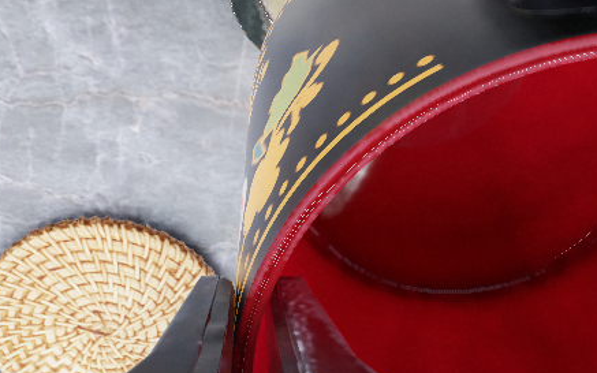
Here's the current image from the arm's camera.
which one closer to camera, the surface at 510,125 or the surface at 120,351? the surface at 510,125
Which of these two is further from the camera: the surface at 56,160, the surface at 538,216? the surface at 56,160
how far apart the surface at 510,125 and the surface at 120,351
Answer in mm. 201 mm
